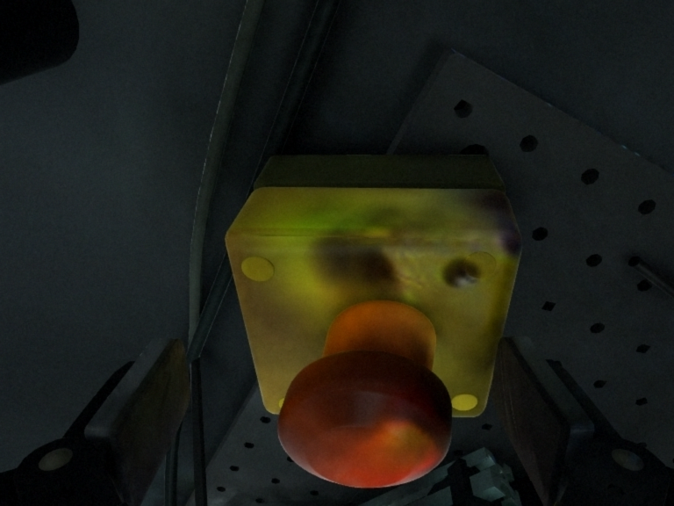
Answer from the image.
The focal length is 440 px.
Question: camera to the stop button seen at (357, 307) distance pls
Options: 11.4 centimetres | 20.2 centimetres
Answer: 11.4 centimetres

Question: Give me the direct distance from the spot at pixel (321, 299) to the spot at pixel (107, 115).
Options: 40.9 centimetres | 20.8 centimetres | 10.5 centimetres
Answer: 10.5 centimetres

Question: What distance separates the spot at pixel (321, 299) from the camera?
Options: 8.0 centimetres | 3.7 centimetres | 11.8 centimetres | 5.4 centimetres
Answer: 11.8 centimetres

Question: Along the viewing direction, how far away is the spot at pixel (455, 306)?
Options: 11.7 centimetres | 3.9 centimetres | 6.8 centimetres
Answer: 11.7 centimetres

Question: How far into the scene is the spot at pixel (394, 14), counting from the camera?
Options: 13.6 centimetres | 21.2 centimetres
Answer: 13.6 centimetres

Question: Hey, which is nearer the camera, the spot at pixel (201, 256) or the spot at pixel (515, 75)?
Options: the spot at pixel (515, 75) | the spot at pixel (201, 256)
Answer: the spot at pixel (515, 75)

